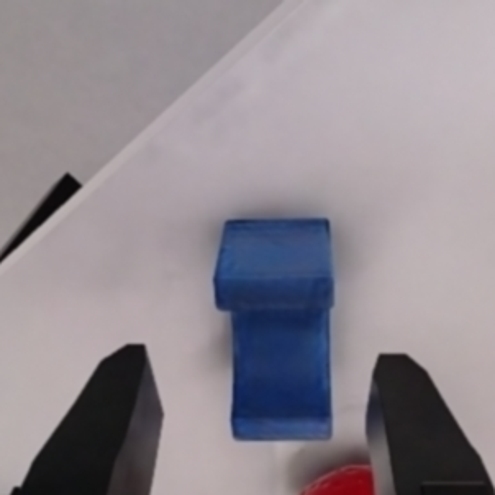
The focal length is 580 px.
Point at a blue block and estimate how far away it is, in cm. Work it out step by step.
Pixel: (284, 374)
Endpoints: (273, 219), (273, 440)
Apparent span = 440 − 219 = 221 px
Physical span ≈ 6.5 cm
Depth = focal length × physical span ÷ apparent span = 580 × 6.5 ÷ 221 = 17.1 cm
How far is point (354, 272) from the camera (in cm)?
17.4
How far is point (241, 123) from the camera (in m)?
0.148
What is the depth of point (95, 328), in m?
0.186
